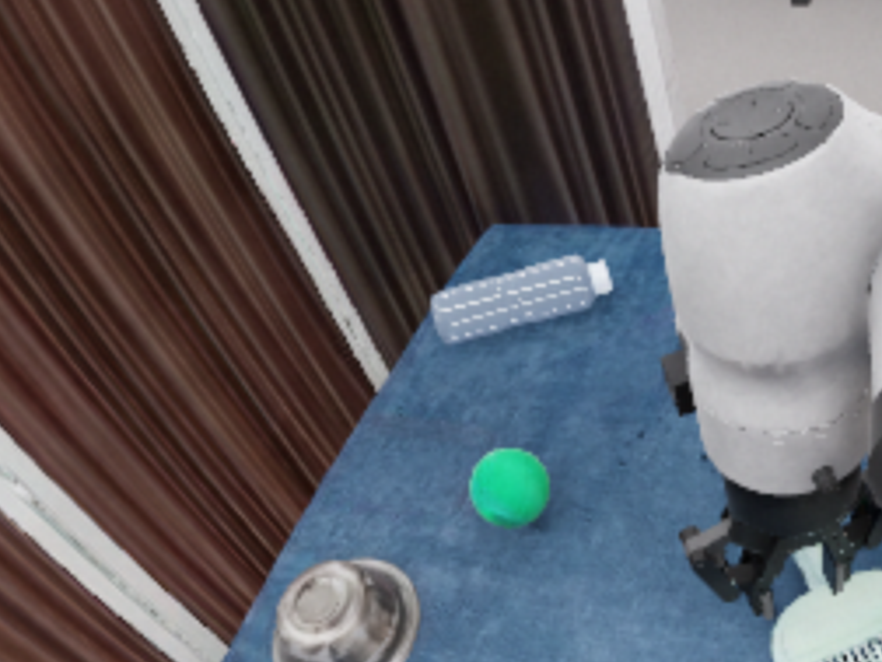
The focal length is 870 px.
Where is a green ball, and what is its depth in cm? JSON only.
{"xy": [509, 492], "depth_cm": 66.6}
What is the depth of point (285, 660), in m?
0.66
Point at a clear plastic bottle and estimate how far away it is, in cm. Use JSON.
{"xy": [526, 295], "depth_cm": 83.0}
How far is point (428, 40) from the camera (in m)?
0.83
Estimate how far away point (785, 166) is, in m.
0.28
